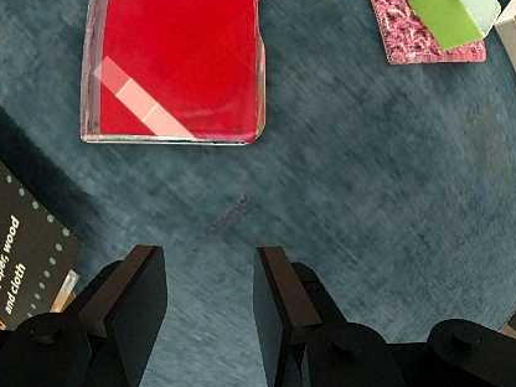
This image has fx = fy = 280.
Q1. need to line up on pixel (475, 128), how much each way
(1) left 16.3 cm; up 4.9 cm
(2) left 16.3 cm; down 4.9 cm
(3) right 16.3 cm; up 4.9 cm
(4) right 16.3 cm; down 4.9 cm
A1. 3

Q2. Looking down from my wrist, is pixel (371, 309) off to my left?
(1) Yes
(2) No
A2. 2

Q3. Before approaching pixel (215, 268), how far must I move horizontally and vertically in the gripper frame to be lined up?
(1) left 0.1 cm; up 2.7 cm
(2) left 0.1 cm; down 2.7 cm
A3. 2

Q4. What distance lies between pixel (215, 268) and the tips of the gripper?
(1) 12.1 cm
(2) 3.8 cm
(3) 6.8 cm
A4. 3

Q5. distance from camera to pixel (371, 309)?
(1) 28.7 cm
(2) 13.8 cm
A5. 2

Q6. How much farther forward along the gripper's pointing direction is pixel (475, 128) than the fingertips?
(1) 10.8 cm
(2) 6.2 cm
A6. 2

